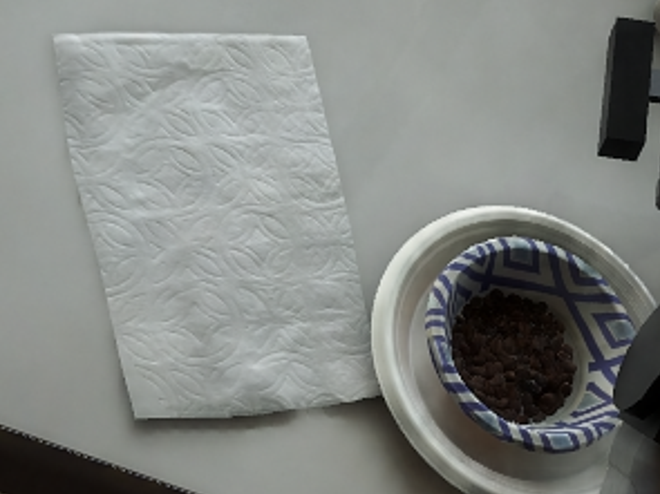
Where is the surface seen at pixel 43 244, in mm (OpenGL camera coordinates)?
(-177, 1, -828)

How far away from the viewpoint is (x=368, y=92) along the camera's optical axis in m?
0.958

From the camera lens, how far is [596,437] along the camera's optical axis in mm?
841

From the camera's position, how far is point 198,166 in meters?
0.884

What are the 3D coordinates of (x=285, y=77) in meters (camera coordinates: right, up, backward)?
(-0.031, 0.118, -0.940)

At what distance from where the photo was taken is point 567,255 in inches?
35.38

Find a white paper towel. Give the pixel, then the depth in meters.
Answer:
[265,224], 0.880 meters

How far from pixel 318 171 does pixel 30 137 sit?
0.632ft

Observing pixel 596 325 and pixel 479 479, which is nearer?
pixel 479 479

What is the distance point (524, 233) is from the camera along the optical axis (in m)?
0.924

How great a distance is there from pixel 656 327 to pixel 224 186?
0.340 meters

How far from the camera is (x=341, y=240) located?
35.16 inches

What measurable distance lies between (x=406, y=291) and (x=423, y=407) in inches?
3.05

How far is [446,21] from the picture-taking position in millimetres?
1011

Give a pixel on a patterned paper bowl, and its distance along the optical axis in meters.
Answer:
(560, 287), 0.906 meters

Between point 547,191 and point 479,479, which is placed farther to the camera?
point 547,191

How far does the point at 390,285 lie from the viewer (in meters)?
0.865

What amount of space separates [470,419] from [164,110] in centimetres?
28.8
